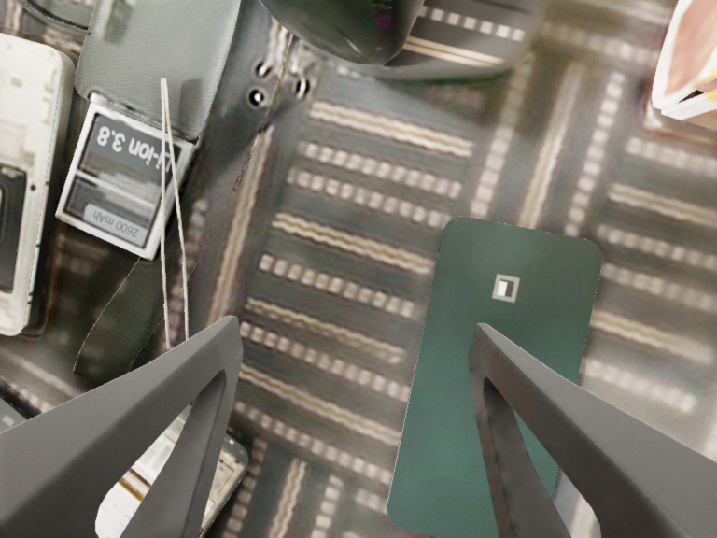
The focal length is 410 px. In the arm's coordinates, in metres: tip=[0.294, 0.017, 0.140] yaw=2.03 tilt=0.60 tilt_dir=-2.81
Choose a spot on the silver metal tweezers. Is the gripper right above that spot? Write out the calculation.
Silver metal tweezers: at (164, 87)
Where the gripper would land: (343, 314)
Gap right in the picture ≈ -0.082 m
Gap up in the picture ≈ 0.098 m
Picture right, in the arm's axes = (cos(yaw), sin(yaw)) = (cos(2.03), sin(2.03)) = (-0.443, 0.896)
Picture up, in the arm's axes = (-sin(yaw), cos(yaw)) = (-0.896, -0.443)
Move = gap right * picture right + gap up * picture up = -0.082 * (-0.443, 0.896) + 0.098 * (-0.896, -0.443) = (-0.051, -0.117) m
Target = tip + move = (0.294, 0.017) + (-0.051, -0.117) = (0.243, -0.100) m
Length of the move = sqrt((-0.051)^2 + (-0.117)^2) = 0.128 m
Lined up (within 0.02 m)? 0.128 >= 0.02, so no
